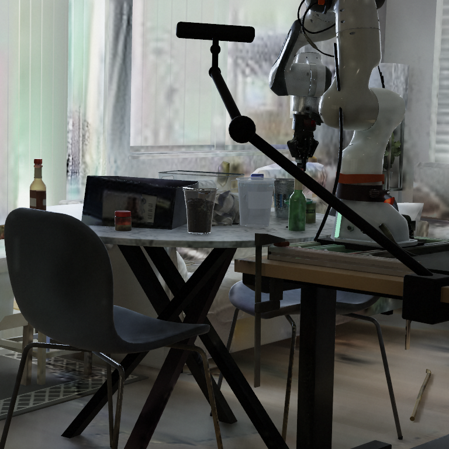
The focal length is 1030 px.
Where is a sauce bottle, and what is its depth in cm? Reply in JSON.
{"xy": [36, 191], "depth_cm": 302.1}
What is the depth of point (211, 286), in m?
3.18
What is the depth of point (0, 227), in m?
4.12
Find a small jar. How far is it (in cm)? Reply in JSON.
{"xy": [122, 226], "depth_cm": 278.4}
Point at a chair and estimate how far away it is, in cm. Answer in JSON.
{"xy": [43, 249], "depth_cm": 269.4}
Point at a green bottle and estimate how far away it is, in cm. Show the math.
Position in the image: (300, 200)
Edge pixels: (288, 204), (306, 205)
Size in pixels = sqrt((306 - 288)**2 + (205 - 204)**2) = 18 px
True size ~ 4.9 cm
Distance = focal length * true size / size in pixels = 1030 * 4.9 / 18 = 280.4 cm
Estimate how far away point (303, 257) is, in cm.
244.2
